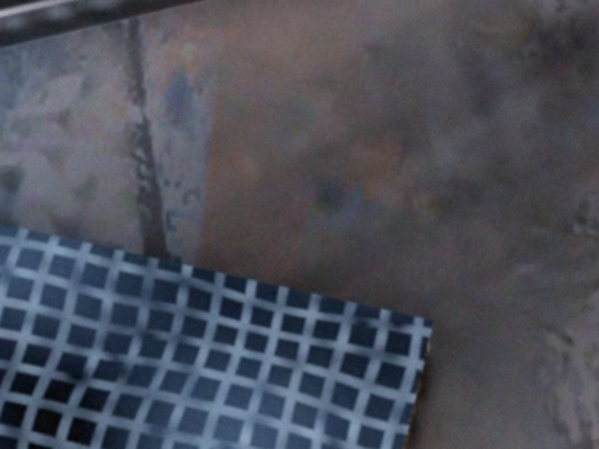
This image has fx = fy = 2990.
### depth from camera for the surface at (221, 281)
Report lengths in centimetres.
Its depth is about 40.8 cm.

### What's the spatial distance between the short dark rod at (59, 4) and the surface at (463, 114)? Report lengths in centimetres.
About 6.1 cm apart.

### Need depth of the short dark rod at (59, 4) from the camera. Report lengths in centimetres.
I'd say 43.7 cm.

